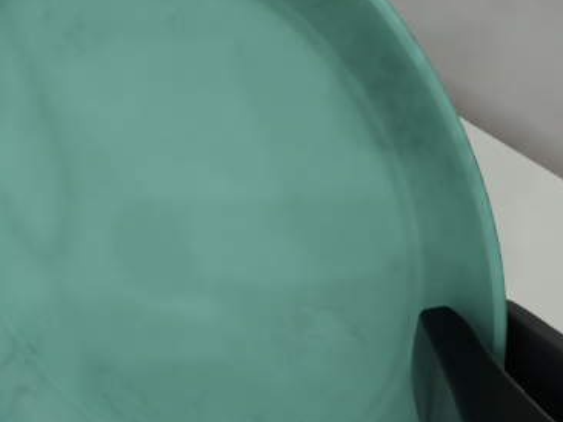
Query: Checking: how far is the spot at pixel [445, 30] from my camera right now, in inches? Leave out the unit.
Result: 15.1
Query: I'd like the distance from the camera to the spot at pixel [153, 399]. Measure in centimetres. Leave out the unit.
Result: 18.1
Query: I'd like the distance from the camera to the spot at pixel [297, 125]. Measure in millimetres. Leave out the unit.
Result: 126
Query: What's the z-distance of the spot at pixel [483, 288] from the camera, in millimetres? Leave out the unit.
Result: 105
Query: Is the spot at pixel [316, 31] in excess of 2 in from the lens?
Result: yes
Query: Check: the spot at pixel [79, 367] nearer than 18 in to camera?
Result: yes
